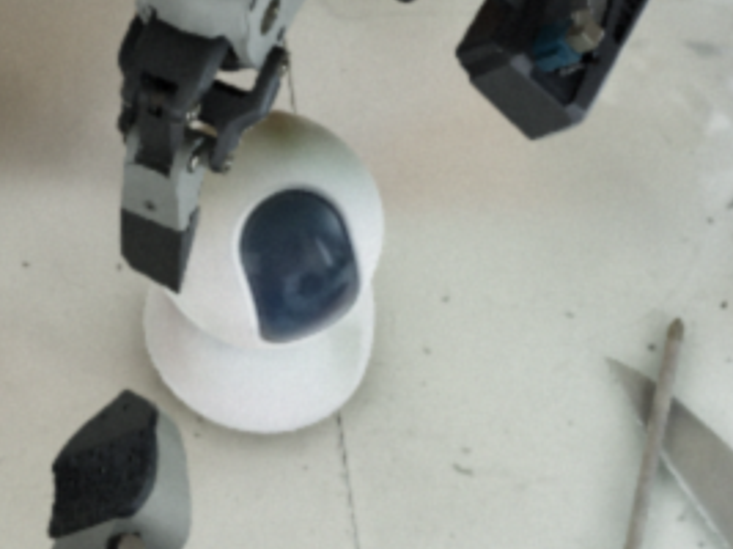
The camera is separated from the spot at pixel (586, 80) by 100.4 centimetres.
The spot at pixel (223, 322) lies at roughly 116.0 centimetres from the camera.
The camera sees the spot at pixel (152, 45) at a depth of 101.9 centimetres.
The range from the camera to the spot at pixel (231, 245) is 114.3 centimetres.
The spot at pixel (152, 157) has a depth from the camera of 104.1 centimetres.
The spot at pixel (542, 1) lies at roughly 100.3 centimetres from the camera.
